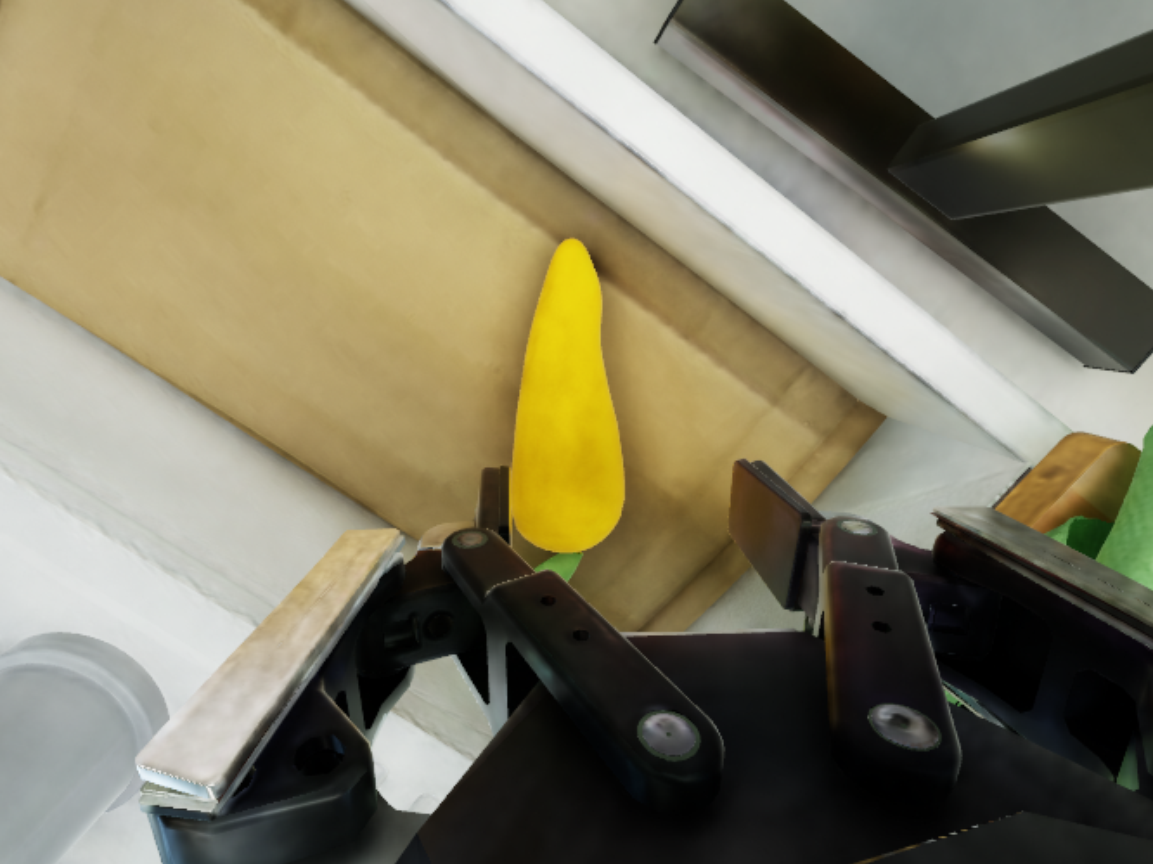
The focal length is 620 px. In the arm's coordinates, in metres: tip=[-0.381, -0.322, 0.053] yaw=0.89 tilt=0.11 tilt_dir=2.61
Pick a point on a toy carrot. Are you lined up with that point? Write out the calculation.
Toy carrot: at (563, 362)
Going straight down, the gripper lands at: (598, 452)
Error right in the picture: about -0.012 m
Error up in the picture: about 0.030 m
Picture right, in the arm's axes = (cos(yaw), sin(yaw)) = (cos(0.89), sin(0.89)) = (0.629, 0.777)
Picture up, in the arm's axes = (-sin(yaw), cos(yaw)) = (-0.777, 0.629)
Move = error right * picture right + error up * picture up = -0.012 * (0.629, 0.777) + 0.030 * (-0.777, 0.629) = (-0.031, 0.010) m
New position = tip + move = (-0.381, -0.322) + (-0.031, 0.010) = (-0.412, -0.312) m
Length of the move = sqrt((-0.031)^2 + 0.010^2) = 0.033 m
Lined up (within 0.02 m)? 0.033 >= 0.02, so no
